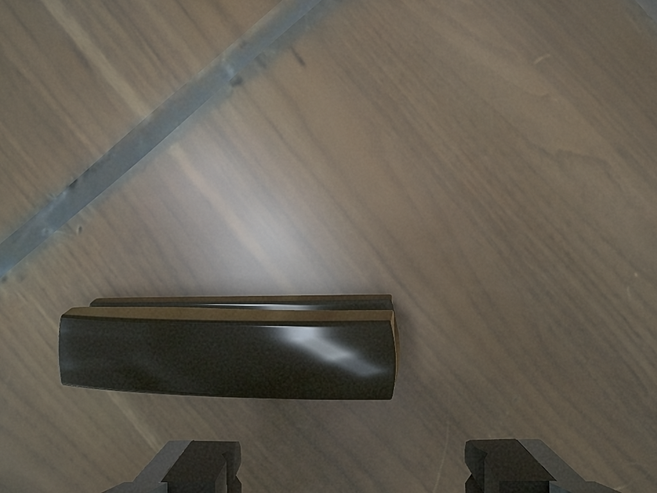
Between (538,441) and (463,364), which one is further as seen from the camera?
(463,364)

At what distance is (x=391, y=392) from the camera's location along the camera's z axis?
0.466 feet

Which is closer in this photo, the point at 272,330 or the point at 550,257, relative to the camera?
the point at 272,330

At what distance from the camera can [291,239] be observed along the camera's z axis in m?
0.20

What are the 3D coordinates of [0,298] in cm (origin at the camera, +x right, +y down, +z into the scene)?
(-17.5, 2.8, 20.3)

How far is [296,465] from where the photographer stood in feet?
0.66

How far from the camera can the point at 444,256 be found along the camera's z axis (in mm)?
201

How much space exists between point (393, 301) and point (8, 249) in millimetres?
207

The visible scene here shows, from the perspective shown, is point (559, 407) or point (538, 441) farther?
point (559, 407)

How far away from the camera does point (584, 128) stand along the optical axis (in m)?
0.20

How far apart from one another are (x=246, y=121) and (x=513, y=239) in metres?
0.15

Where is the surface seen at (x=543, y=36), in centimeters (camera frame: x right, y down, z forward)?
(11.3, -11.1, 20.1)

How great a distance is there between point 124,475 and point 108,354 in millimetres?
91

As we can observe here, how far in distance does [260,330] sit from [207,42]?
158 mm

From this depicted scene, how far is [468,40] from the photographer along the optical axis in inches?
7.94

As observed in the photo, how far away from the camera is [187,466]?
7.0 cm

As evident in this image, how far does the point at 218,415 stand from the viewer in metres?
0.20
